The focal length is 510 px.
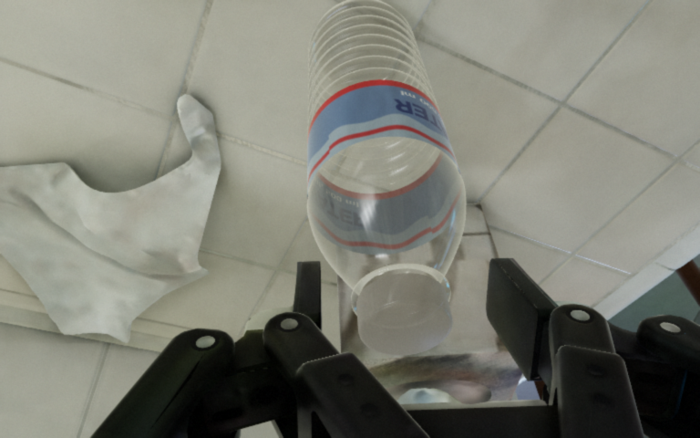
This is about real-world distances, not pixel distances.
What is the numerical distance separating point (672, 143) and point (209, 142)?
0.321 meters

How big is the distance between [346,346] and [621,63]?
0.240 meters

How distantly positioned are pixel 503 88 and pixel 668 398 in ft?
0.789

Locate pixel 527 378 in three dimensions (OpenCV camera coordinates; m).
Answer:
(0.048, 0.043, 0.138)

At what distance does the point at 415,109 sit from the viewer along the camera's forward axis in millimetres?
194

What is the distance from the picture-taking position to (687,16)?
0.296 meters

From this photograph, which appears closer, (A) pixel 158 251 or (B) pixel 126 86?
(B) pixel 126 86

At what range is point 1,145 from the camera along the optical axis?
0.330 metres

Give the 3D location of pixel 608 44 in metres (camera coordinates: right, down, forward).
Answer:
(0.155, -0.105, 0.305)

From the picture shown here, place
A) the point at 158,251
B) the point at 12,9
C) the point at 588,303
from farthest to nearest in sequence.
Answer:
the point at 588,303
the point at 158,251
the point at 12,9

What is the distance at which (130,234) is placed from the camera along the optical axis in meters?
0.322

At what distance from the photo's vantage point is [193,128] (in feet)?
1.049

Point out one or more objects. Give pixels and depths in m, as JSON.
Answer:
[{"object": "crumpled cloth", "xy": [90, 283], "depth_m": 0.406}, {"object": "clear water bottle", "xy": [363, 98], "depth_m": 0.197}]

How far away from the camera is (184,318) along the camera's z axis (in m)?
0.468

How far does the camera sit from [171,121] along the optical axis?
0.326 metres

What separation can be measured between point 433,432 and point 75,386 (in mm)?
434

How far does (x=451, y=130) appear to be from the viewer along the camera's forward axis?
0.341 metres
